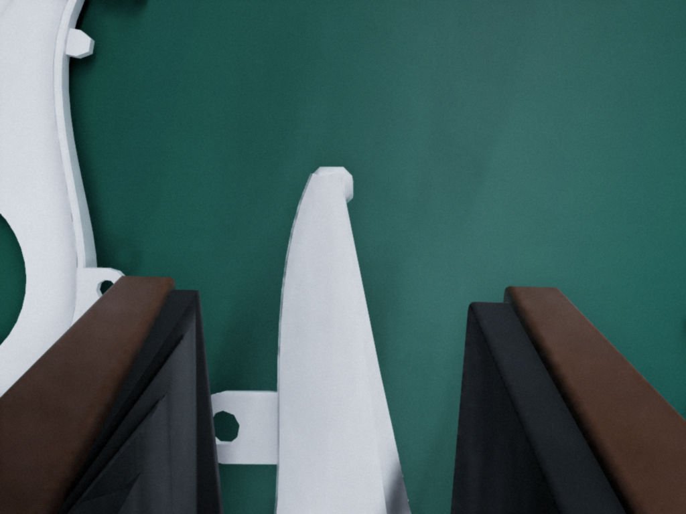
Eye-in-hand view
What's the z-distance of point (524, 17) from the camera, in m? Roughly 0.123m
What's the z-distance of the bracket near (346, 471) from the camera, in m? Roughly 0.066m
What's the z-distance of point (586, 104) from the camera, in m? Roughly 0.123m
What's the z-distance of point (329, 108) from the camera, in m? Roughly 0.123m
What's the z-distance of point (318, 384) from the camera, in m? Roughly 0.067m
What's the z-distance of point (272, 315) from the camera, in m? Roughly 0.124m
